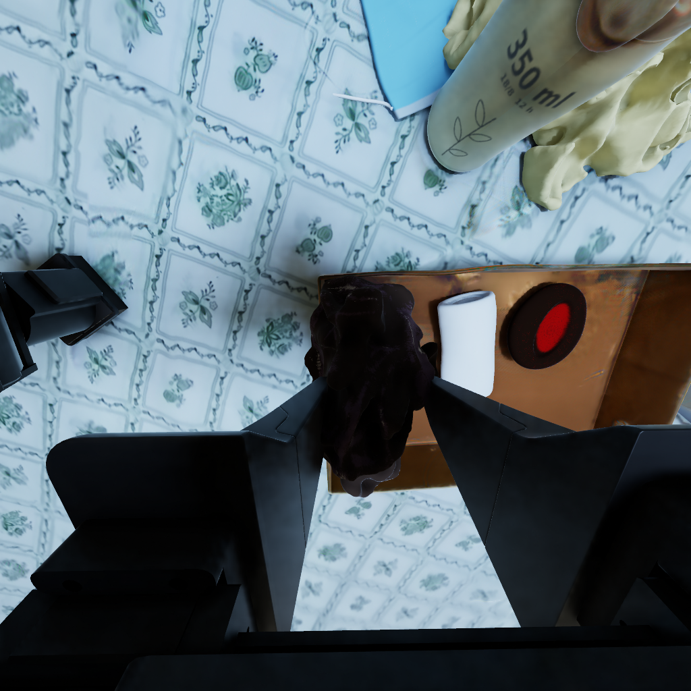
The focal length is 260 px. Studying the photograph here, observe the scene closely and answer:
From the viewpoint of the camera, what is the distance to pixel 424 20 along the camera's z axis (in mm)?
198

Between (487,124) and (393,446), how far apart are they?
0.203 m

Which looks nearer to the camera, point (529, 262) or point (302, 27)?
point (302, 27)

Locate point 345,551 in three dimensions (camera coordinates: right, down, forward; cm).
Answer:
(0.1, 30.9, 38.4)

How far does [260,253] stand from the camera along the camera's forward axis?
0.804 ft

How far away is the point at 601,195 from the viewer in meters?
0.242

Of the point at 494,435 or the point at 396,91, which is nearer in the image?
the point at 494,435

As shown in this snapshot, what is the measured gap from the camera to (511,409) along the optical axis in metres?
0.071

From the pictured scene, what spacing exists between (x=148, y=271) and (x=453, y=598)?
2.097ft

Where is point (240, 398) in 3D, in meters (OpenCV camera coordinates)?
(-0.118, 0.060, 0.289)

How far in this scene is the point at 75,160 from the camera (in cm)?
21.9

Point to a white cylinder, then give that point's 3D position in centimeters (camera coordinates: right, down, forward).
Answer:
[463, 355], at (11.7, 1.0, 25.3)

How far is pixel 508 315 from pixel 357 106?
0.240 metres

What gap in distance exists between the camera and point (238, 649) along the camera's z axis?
0.111 feet

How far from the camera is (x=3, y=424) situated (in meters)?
0.297

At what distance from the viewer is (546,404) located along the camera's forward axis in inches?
12.17

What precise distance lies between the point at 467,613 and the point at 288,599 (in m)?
0.606

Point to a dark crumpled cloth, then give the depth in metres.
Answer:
(385, 396), 0.088 metres

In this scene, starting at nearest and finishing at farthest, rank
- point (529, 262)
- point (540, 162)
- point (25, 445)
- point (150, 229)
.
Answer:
point (540, 162) → point (150, 229) → point (529, 262) → point (25, 445)
